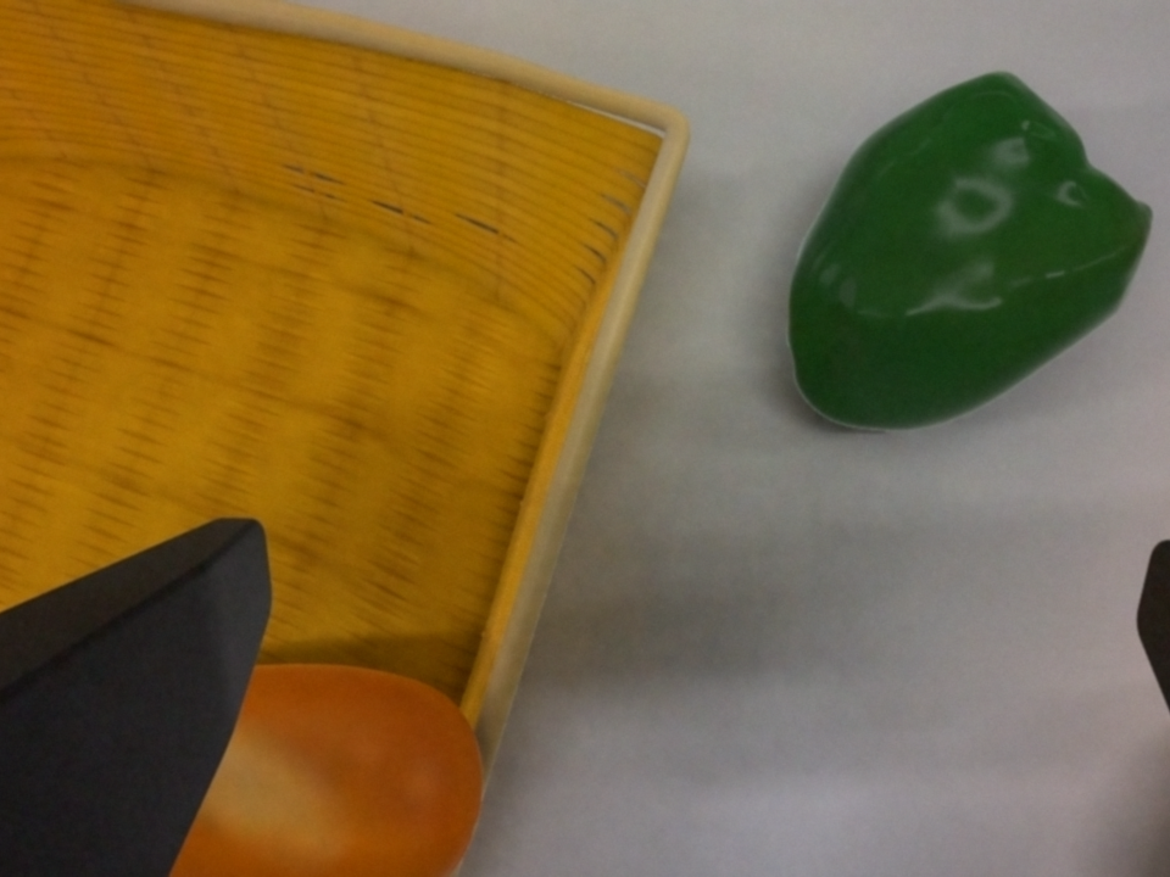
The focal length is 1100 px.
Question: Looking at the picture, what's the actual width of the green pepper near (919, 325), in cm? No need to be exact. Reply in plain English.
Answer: The green pepper near (919, 325) has a width of 9 cm.

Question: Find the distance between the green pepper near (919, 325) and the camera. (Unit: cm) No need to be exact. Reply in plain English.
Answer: Along the camera's viewing axis, the green pepper near (919, 325) is 27 cm out.

